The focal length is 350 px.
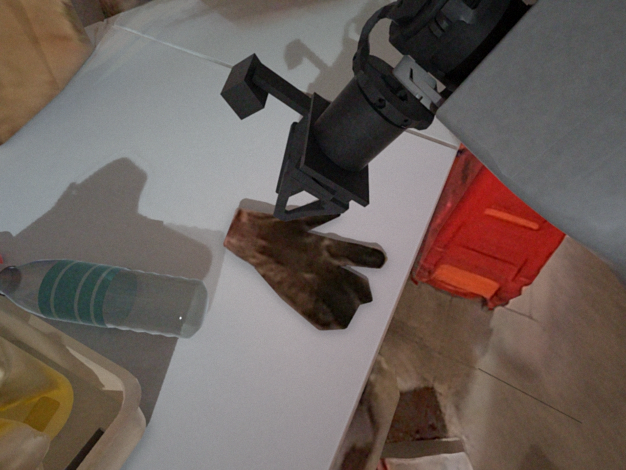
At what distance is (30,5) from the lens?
465 mm

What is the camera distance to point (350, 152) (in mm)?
273

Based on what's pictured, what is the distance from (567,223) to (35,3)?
66.4 cm

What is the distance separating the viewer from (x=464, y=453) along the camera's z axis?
2.907 ft

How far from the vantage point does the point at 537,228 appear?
104.4 centimetres

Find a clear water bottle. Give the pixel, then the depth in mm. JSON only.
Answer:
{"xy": [74, 302], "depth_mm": 302}

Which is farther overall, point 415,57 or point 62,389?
point 62,389

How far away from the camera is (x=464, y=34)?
7.94 inches

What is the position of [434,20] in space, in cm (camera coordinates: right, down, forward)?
(6.7, -11.8, 19.2)

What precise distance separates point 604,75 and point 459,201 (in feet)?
3.33

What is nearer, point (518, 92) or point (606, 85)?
point (606, 85)

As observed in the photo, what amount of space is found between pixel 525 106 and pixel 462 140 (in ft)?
0.11

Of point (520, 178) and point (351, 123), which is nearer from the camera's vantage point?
point (520, 178)

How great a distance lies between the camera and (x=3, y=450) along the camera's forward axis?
0.19 metres

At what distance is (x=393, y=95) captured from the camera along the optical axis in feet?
0.82

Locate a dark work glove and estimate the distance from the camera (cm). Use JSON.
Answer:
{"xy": [284, 257], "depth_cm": 40.2}

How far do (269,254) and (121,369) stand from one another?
19.1 cm

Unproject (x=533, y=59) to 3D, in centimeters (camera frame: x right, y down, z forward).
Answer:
(10.7, -8.5, 16.9)

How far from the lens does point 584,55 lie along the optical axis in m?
0.15
